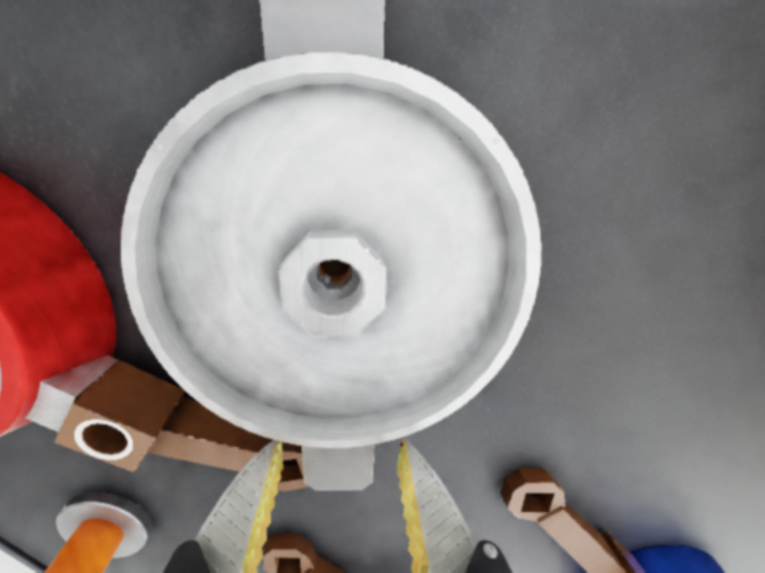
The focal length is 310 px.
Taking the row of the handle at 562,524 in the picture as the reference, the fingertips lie above it.
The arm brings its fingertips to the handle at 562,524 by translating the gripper 5.3in right, 3.7in down and 1.2in forward.
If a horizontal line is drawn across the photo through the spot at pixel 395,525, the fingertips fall above it.
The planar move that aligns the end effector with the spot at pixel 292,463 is 1.2in left and 2.4in down.
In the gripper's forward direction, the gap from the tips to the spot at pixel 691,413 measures 1.8in.
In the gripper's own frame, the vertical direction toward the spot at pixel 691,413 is down.
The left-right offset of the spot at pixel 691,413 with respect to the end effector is 7.8in right.
